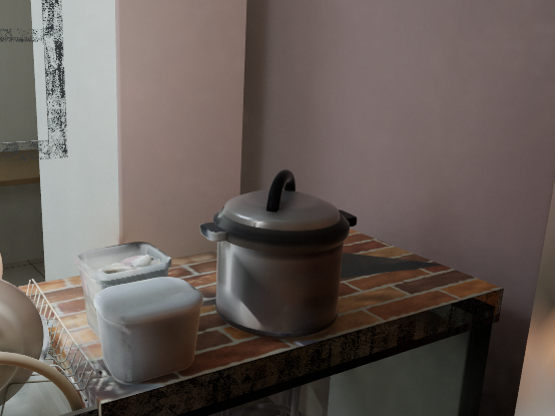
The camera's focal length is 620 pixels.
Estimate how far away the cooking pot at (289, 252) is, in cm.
115.9
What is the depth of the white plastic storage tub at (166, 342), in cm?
102.5
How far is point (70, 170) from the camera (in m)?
2.245
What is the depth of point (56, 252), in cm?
249.4
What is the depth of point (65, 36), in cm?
211.9
